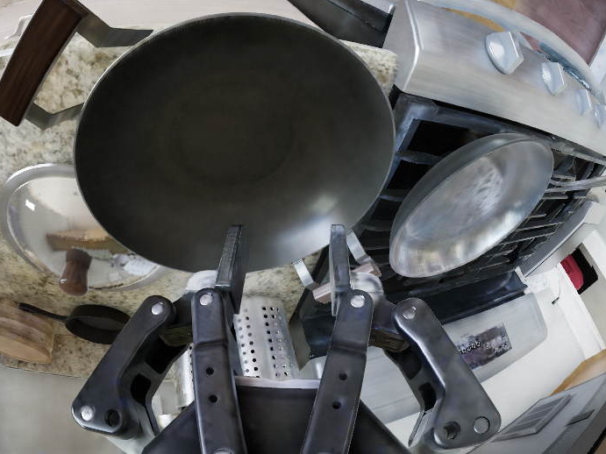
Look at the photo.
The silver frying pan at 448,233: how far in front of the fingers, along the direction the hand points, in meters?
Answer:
Around 0.215 metres
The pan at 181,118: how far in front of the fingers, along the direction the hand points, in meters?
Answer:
Around 0.135 metres
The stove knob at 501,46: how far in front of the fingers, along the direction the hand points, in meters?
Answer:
Around 0.200 metres
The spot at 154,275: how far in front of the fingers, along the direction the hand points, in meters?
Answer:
Around 0.148 metres
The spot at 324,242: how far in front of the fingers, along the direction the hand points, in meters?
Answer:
Around 0.127 metres
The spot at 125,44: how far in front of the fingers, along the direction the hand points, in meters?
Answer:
Around 0.063 metres
